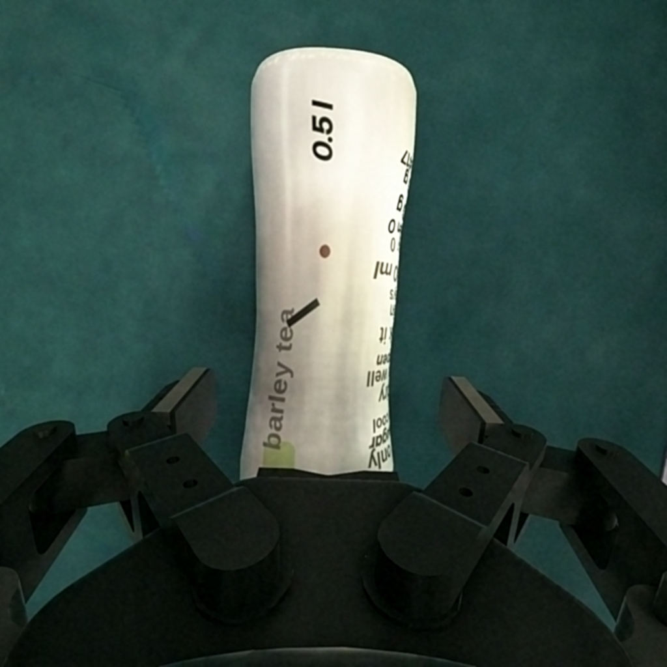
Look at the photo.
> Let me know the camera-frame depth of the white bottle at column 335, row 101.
Around 11.9 cm
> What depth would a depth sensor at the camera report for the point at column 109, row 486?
Around 9.6 cm
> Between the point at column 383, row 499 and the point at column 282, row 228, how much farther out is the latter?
Around 4.9 cm
